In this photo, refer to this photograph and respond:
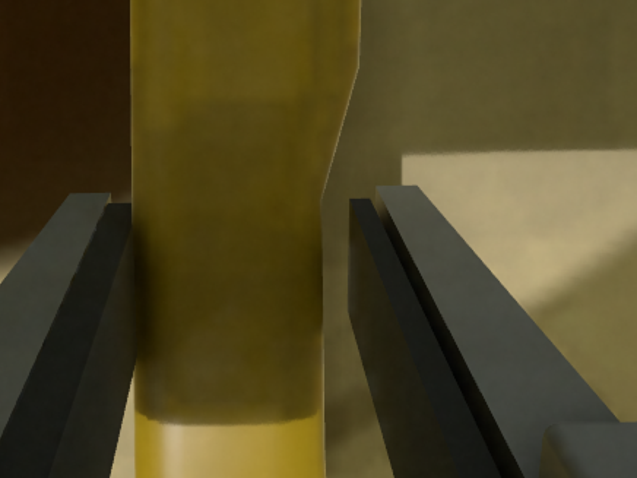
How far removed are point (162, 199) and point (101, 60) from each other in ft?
0.196

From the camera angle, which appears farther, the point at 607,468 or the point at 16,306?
the point at 16,306

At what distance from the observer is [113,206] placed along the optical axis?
0.254ft

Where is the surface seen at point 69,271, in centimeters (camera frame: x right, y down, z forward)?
(-1.9, 0.3, 6.2)

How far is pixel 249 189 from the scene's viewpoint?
0.072m

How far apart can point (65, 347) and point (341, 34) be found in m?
0.036

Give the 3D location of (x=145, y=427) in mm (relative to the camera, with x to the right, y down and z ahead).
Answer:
(-16, 17, 76)

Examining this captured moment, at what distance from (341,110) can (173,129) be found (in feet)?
0.049

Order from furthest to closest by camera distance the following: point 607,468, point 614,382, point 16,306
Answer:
point 614,382 > point 16,306 > point 607,468

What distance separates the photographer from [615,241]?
137 mm

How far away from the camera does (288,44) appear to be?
69 millimetres

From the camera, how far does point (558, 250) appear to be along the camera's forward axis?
0.448 feet

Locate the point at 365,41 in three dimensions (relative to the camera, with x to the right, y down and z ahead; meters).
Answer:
(0.007, -0.030, 0.125)

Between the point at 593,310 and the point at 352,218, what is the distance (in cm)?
7.5

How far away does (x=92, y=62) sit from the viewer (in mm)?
122

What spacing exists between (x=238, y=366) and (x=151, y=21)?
3.1 cm

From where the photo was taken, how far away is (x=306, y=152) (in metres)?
0.072

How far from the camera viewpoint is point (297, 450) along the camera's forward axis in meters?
0.077

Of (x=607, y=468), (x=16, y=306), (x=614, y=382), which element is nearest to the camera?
(x=607, y=468)

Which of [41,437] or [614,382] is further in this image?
[614,382]

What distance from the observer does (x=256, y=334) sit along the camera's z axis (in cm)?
7.4

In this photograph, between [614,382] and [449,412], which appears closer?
[449,412]

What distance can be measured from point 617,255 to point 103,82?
3.37 inches
